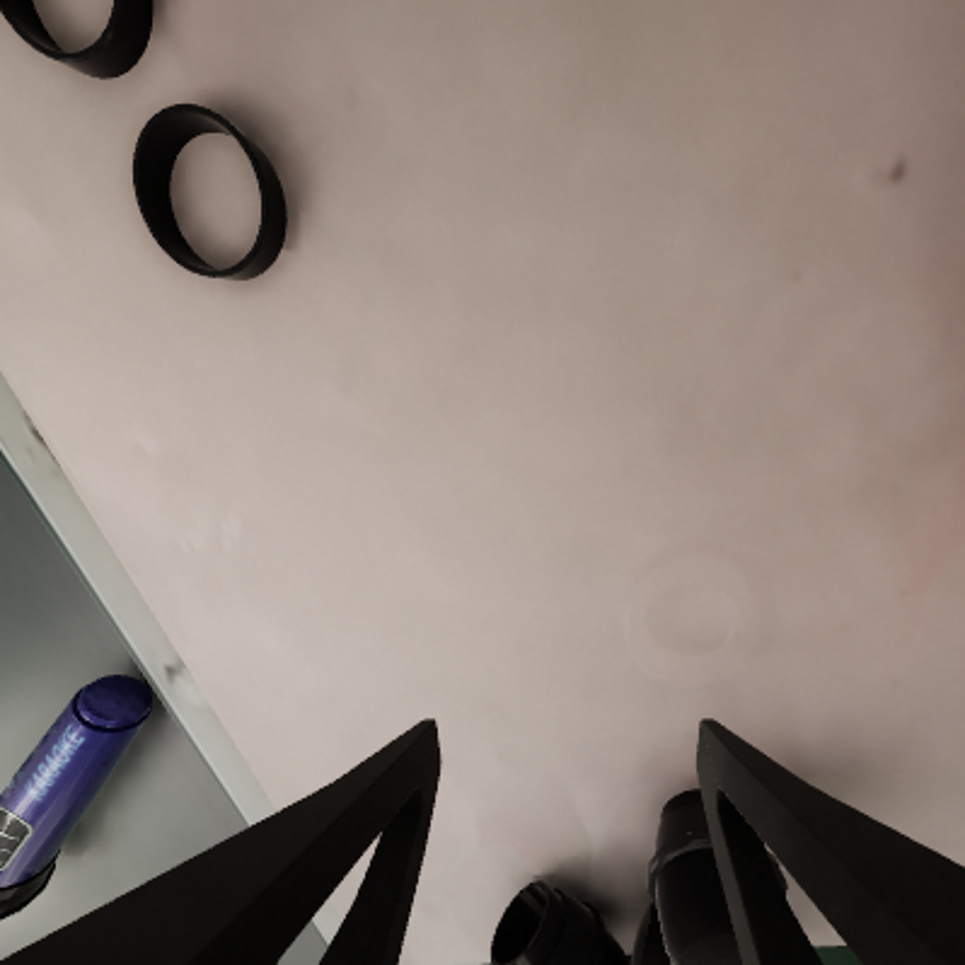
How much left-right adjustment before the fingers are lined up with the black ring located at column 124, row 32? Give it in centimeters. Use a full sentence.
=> The side-to-side move that centers the gripper on the black ring located at column 124, row 32 is 12.7 cm left.
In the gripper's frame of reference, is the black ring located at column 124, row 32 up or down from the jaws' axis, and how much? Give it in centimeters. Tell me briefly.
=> Move the gripper 17.1 cm up.
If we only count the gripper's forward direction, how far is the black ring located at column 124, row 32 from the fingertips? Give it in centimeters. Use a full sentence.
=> Counting only the direction the gripper points, the black ring located at column 124, row 32 is ahead of the jaw tips by 8.5 cm.
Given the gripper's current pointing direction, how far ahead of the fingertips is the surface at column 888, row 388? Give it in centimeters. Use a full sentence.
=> The forward distance from the fingertips along the tool axis to the surface at column 888, row 388 is 6.8 cm.
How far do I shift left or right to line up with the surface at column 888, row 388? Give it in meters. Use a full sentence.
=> The side-to-side move that centers the gripper on the surface at column 888, row 388 is 0.097 m right.
